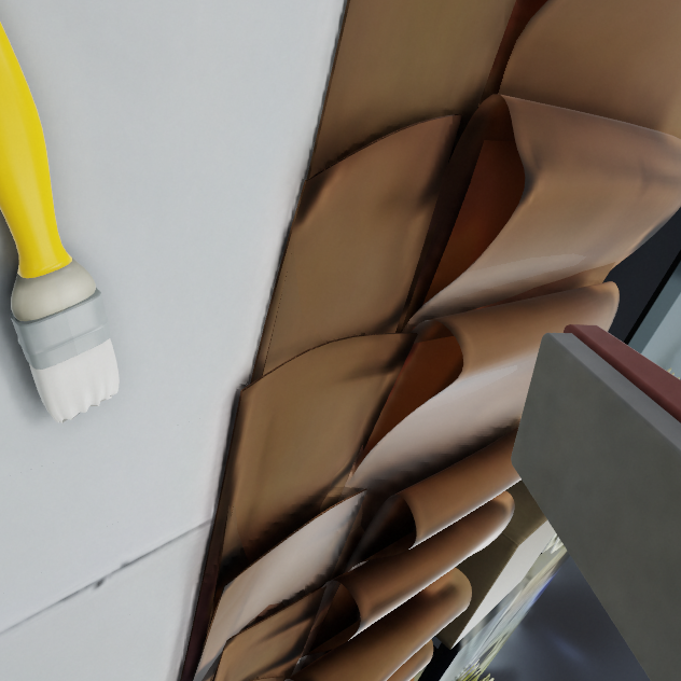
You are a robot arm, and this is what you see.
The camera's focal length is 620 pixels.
Depth reading at the yellow brush @ column 57, row 338? Tell me briefly. The yellow brush @ column 57, row 338 sits about 21 centimetres away.
in the picture how much farther away the spot at column 359, row 524 is than the spot at column 558, row 15
Tell me briefly. 21 centimetres more distance.
Does the spot at column 51, row 174 fall at a range of less than 30 centimetres from the camera? (Y/N) Y.
